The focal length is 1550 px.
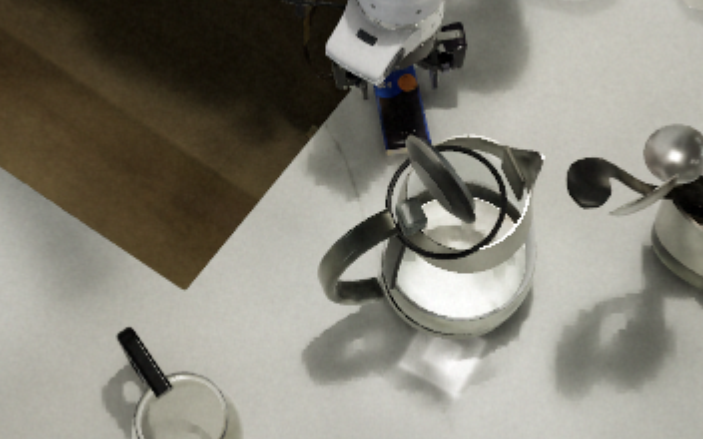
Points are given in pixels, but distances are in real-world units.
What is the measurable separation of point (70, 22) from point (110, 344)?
1299 millimetres

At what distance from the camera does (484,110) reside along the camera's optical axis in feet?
5.572

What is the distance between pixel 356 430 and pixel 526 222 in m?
0.293

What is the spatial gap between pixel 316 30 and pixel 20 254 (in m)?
1.223

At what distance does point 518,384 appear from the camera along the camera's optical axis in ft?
5.193

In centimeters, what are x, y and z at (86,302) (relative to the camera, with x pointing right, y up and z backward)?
(-27.3, -8.5, -162.3)

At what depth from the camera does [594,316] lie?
5.277 feet

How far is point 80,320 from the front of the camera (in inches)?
63.62

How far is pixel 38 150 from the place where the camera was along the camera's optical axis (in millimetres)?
2693

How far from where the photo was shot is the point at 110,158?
8.811ft

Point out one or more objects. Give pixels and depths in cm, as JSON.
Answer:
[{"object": "glass electric kettle", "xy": [480, 182], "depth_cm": 158.7}, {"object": "small steel ladle", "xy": [684, 154], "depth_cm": 148.0}]

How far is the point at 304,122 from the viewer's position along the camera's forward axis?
2.706 meters

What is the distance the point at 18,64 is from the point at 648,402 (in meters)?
1.548

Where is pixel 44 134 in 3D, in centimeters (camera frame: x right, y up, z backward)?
(-53.0, 14.7, -270.4)

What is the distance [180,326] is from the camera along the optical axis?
161.2 cm
